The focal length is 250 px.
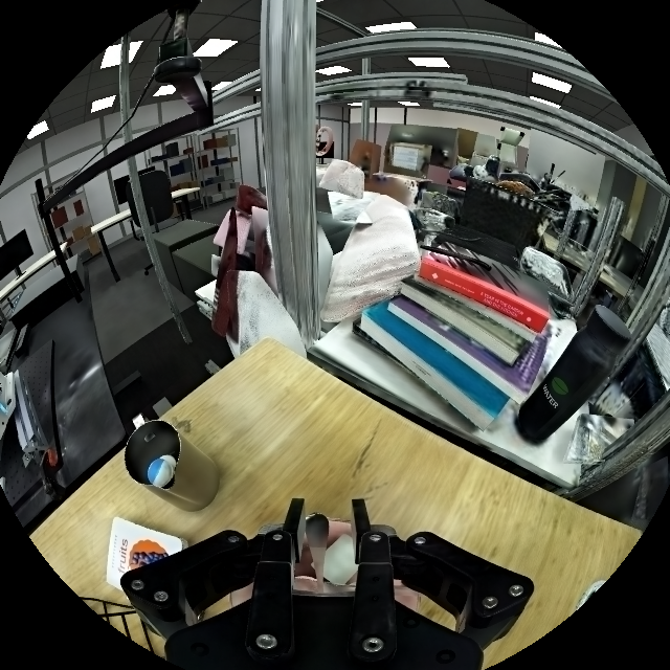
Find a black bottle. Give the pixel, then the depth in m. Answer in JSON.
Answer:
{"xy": [550, 395], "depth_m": 0.260}

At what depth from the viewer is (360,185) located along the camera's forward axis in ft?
2.052

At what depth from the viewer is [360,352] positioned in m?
0.457

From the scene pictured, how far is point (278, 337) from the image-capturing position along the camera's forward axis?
47.8 centimetres

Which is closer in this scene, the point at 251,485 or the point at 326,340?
the point at 251,485

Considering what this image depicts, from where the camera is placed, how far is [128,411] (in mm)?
1047

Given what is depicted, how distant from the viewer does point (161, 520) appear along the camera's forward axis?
0.593ft

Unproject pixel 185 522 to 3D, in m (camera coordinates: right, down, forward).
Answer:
(-0.162, 0.204, 0.186)

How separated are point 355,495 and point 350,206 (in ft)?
3.226

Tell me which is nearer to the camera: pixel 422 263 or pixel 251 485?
pixel 251 485

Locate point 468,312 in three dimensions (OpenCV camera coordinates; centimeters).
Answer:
(21.6, -3.6, 36.8)

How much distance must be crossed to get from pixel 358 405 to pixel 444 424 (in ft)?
0.499

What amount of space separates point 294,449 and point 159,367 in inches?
58.03

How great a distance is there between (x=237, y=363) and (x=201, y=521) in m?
0.233

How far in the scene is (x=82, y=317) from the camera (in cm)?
48.1

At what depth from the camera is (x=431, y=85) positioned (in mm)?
248

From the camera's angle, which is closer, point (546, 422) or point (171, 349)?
point (546, 422)

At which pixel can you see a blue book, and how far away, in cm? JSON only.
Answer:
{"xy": [470, 393], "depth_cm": 30.5}

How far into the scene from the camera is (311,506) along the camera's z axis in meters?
0.218
